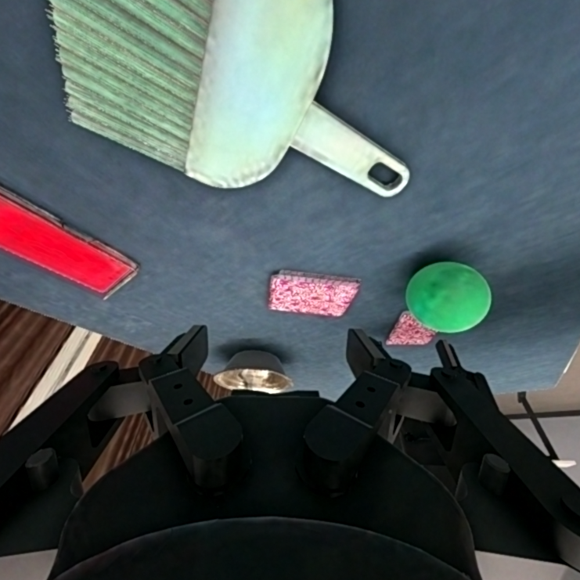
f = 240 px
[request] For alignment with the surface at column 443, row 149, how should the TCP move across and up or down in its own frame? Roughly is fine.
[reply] right by 4 inches, then up by 5 inches
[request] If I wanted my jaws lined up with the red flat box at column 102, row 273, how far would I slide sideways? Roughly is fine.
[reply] left by 7 inches
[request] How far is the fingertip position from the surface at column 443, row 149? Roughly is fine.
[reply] 6 inches
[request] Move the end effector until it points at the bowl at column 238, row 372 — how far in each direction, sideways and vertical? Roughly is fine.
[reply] left by 3 inches, then down by 8 inches
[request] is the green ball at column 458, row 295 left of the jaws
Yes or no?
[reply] no
